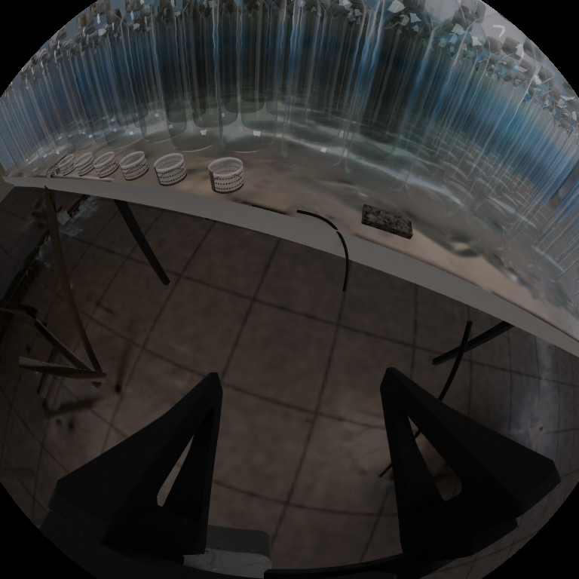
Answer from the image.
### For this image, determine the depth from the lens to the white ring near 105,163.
~8.0 in.

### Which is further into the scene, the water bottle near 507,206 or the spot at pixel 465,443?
The water bottle near 507,206.

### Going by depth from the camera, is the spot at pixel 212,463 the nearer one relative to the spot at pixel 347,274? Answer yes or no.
Yes.

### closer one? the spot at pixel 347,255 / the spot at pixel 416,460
The spot at pixel 416,460.

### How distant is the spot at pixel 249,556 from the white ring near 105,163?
~38.5 in.

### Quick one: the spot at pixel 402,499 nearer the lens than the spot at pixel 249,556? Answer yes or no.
Yes.

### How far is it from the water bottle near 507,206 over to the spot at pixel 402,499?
~10.2 in.

